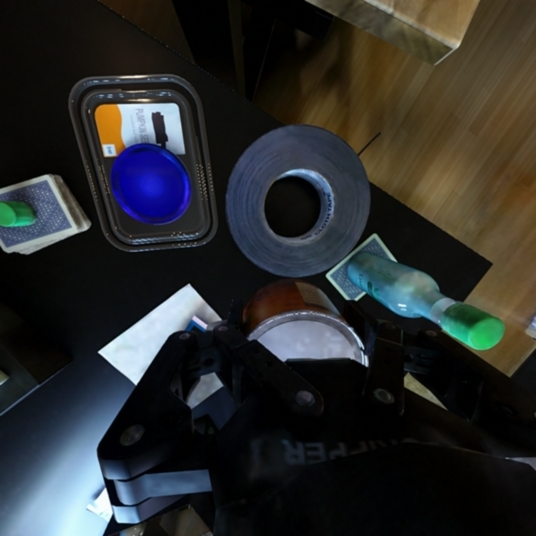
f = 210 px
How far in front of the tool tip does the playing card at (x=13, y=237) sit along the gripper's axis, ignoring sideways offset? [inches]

~4.0 in

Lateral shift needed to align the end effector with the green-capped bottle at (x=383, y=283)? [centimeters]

Right by 9.8 cm

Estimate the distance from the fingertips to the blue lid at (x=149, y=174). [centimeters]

~21.8 cm

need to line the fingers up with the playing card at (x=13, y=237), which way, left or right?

Left

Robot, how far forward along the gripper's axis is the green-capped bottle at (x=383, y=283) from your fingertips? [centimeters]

~4.1 cm

